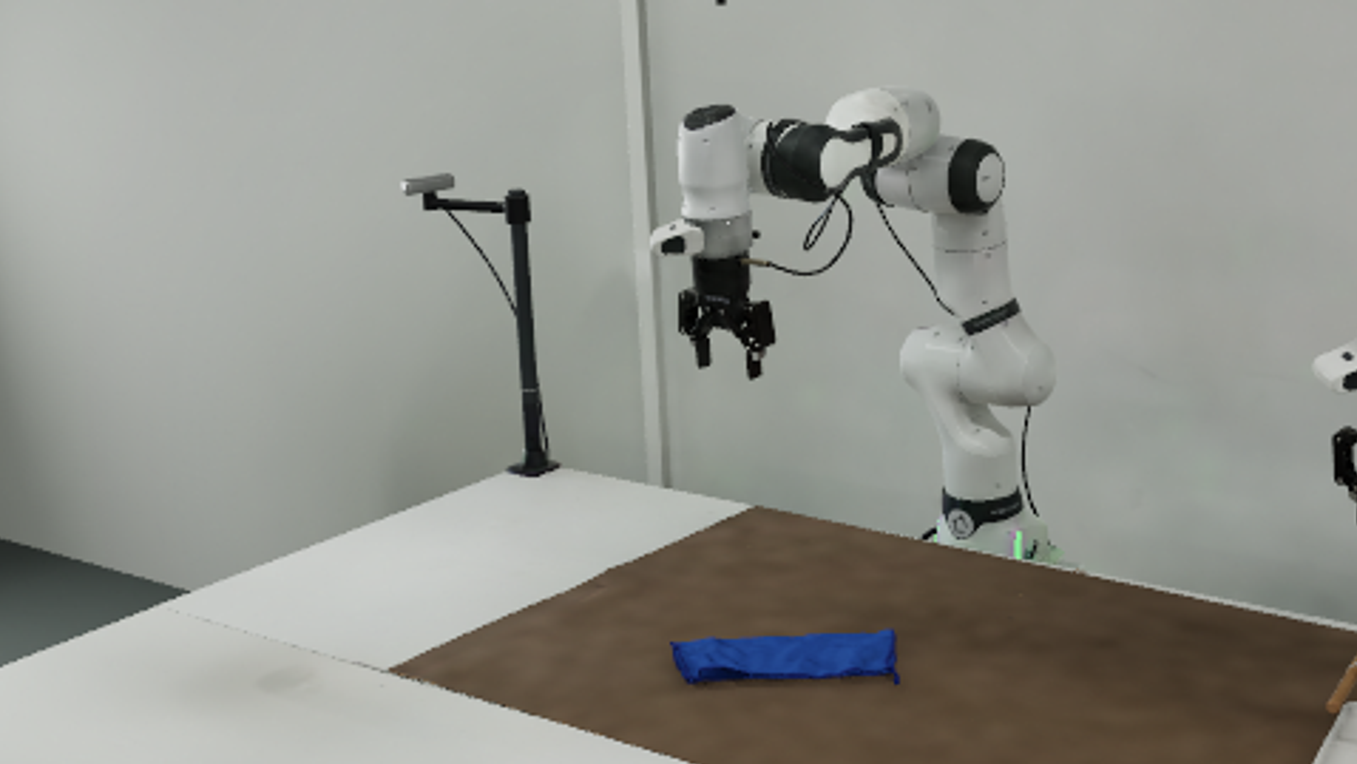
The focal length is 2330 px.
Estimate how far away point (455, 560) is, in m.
3.50
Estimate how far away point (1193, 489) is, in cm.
383.9
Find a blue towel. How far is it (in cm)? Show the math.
Position in the image: (708, 660)
Endpoints: (673, 657), (896, 657)
Size in the image = 896 - 673 = 223 px
True size: about 29.1 cm
Distance = focal length * true size / size in the image = 2330 * 29.1 / 223 = 304.0 cm
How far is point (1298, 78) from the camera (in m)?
3.54
